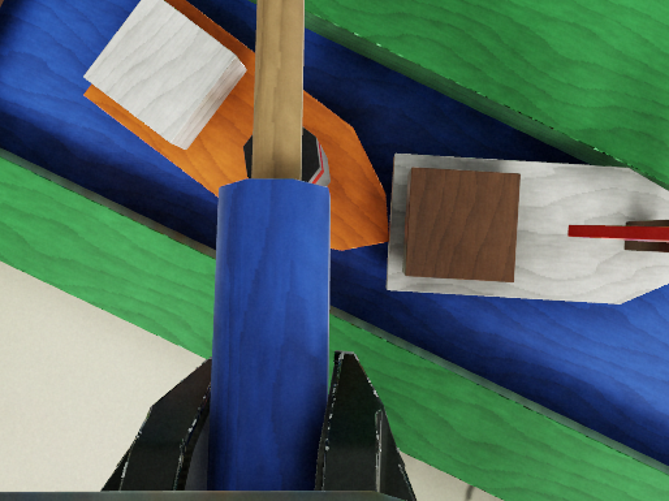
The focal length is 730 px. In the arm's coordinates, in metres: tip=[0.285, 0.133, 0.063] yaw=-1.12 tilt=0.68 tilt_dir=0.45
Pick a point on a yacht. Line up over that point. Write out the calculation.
Yacht: at (512, 225)
Spot straight below the gripper: (311, 318)
Offset right in the image ≈ 0.053 m
Offset up in the image ≈ 0.025 m
Image right, in the arm's axes = (cos(yaw), sin(yaw)) = (cos(-1.12), sin(-1.12)) = (0.436, -0.900)
Image up, in the arm's axes = (-sin(yaw), cos(yaw)) = (0.900, 0.436)
Move = offset right × image right + offset up × image up = 0.053 × (0.436, -0.900) + 0.025 × (0.900, 0.436) = (0.046, -0.037) m
Goal = tip + move = (0.285, 0.133) + (0.046, -0.037) = (0.331, 0.096) m
Length of the move = √(0.046² + (-0.037)²) = 0.059 m
Already lined up (within 0.02 m)? 0.059 ≥ 0.02, so no
